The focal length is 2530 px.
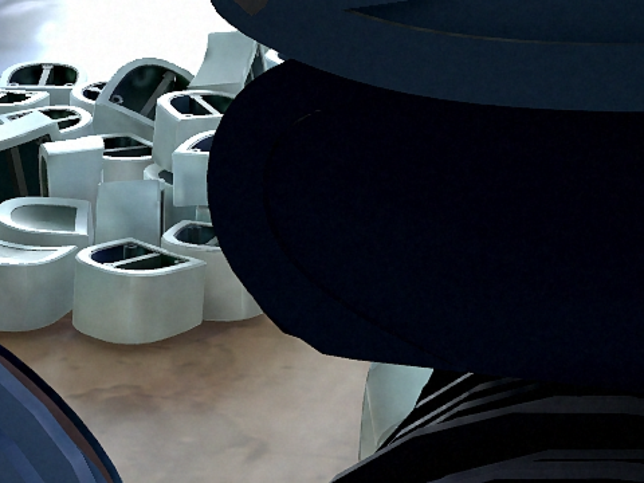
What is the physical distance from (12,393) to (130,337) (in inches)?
19.53

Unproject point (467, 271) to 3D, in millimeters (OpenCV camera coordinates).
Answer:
(30, 6, 522)

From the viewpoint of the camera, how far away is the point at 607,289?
0.514m

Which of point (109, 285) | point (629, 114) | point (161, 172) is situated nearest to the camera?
point (629, 114)

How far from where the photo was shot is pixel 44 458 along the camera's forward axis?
53.3 cm

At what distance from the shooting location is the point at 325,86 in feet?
1.689

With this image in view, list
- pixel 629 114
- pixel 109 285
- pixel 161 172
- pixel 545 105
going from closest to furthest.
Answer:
pixel 545 105, pixel 629 114, pixel 109 285, pixel 161 172

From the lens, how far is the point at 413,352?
530 millimetres

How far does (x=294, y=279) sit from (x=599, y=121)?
0.074 metres

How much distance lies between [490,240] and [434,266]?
14 millimetres

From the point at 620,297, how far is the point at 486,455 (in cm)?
4.3

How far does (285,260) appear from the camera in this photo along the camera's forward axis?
0.530m

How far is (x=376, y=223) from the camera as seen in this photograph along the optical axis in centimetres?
52.4

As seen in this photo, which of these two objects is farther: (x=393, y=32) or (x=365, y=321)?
(x=365, y=321)

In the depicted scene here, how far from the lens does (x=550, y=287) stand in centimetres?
51.7

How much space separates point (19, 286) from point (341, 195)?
1.720 feet

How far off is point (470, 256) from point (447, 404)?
0.042 meters

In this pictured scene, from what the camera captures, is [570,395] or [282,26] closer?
[282,26]

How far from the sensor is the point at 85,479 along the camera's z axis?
1.753ft

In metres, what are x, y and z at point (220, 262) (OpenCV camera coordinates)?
(-0.042, 0.009, 1.043)

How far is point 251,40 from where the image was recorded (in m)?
1.200

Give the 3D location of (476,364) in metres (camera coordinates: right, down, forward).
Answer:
(0.032, 0.026, 0.527)

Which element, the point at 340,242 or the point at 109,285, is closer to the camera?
the point at 340,242
